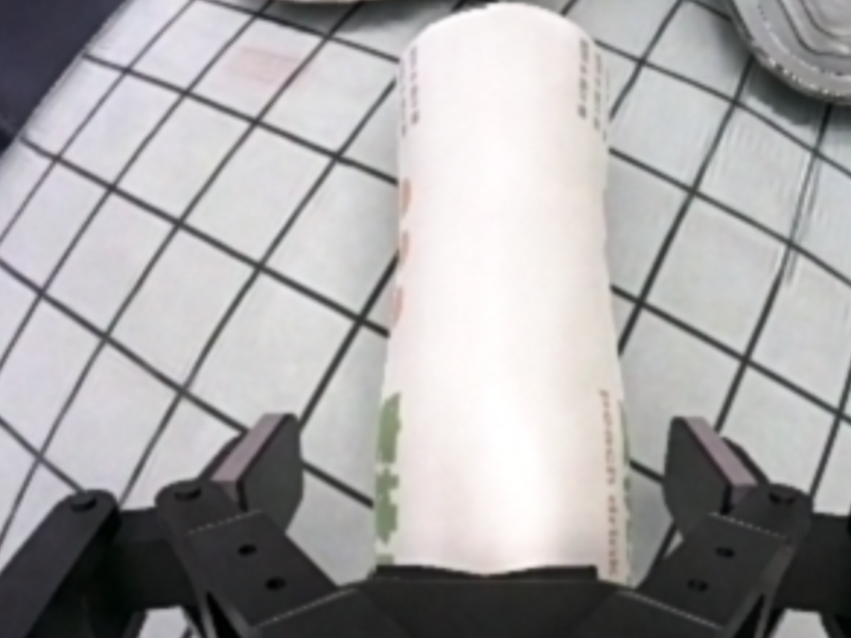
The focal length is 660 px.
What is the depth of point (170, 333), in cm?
18.9
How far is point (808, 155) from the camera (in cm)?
21.4
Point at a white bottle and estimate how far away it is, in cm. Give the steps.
Location: (505, 88)
Endpoints: (394, 294), (611, 294)
Size in the image = 611 − 394 = 217 px
True size ≈ 5.1 cm
Depth = focal length × true size ÷ size in the image = 660 × 5.1 ÷ 217 = 15.5 cm
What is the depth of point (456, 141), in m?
0.147
